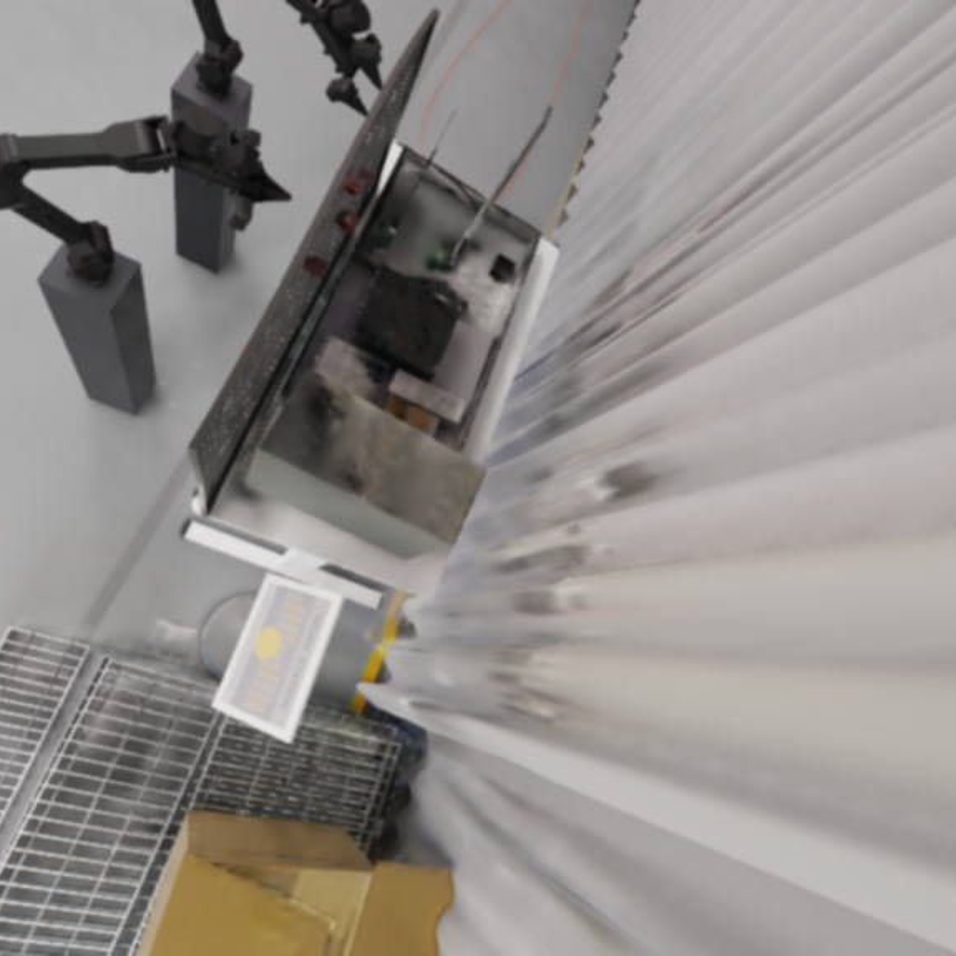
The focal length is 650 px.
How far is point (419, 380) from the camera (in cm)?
170.5
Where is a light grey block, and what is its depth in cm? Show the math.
Pixel: (442, 405)
Edge pixels: (390, 381), (461, 415)
Apparent size = √((461 − 390)² + (415 − 381)²) = 79 px
Real size ≈ 20.4 cm
Distance = focal length × real size ÷ apparent size = 650 × 20.4 ÷ 79 = 167.8 cm
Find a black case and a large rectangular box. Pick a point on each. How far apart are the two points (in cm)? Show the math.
Black case: pixel (400, 339), depth ≈ 166.7 cm
Large rectangular box: pixel (399, 490), depth ≈ 131.5 cm
Offset across the image ≈ 39.3 cm
Depth offset = 166.7 − 131.5 = 35.2 cm
Distance = √(offset across the image² + depth offset²) = √(39.3² + 35.2²) = 52.8 cm
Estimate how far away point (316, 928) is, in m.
1.601
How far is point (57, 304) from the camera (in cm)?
146.9
